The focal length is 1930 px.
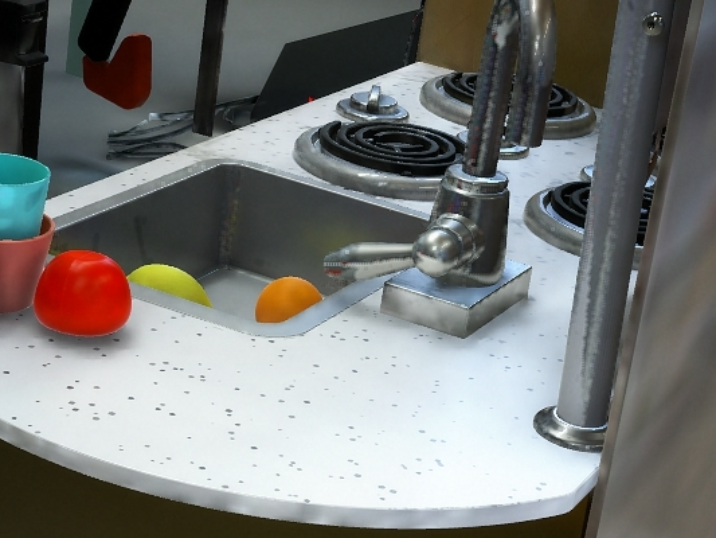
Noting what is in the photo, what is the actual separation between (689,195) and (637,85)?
6.0 cm

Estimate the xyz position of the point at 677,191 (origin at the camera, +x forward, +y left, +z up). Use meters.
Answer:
(0.858, -0.142, 0.034)

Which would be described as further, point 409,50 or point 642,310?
point 409,50

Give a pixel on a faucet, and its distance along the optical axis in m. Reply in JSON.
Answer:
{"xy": [531, 41], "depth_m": 0.929}

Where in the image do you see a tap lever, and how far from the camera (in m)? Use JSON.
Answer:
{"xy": [431, 245], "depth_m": 0.998}

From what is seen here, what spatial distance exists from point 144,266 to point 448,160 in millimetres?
238

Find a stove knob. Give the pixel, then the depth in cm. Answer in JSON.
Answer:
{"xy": [379, 106], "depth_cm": 138.0}

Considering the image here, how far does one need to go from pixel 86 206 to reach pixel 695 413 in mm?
371

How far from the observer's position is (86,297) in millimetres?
927

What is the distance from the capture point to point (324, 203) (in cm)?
121.8

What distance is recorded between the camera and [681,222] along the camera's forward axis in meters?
0.881

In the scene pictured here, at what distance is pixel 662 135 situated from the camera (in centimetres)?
140.9

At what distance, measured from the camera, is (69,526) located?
105.1 cm

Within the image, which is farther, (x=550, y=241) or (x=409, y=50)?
(x=409, y=50)

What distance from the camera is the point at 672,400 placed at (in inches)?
38.00

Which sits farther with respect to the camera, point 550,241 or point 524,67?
point 550,241

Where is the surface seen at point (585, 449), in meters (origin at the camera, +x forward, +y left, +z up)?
(0.904, -0.106, -0.085)

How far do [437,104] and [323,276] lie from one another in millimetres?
248

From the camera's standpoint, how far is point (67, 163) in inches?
117.23

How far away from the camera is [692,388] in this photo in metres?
1.000
